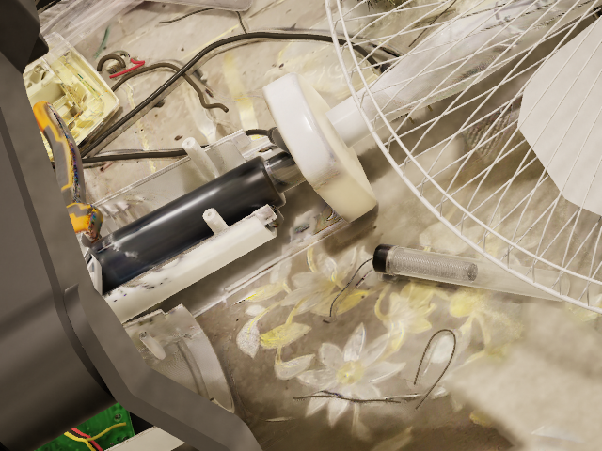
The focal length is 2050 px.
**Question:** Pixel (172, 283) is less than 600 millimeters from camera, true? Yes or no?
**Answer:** no

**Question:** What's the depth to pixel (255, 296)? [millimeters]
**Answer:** 1170 millimeters

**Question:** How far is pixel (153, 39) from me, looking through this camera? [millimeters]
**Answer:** 1327 millimeters

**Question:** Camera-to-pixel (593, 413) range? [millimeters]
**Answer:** 1030 millimeters

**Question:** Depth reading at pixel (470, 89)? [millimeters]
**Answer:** 1184 millimeters

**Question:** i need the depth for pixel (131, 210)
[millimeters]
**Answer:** 1208 millimeters

